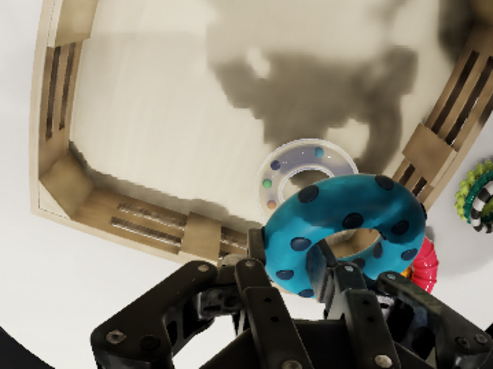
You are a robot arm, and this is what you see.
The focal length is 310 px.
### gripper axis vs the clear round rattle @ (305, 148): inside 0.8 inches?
no

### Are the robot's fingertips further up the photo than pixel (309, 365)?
yes

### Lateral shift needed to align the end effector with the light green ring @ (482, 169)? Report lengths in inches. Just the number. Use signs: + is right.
+7.7

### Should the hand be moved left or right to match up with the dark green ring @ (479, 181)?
right

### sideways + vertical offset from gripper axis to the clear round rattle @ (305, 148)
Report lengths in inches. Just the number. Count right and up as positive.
(+0.8, +1.8)

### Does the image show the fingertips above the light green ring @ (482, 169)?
no

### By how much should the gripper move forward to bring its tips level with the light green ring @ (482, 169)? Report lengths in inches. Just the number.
2.6

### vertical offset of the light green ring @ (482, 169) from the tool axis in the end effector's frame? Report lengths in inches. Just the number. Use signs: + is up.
+1.6

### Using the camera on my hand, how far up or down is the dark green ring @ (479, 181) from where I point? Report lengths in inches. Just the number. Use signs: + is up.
+1.2

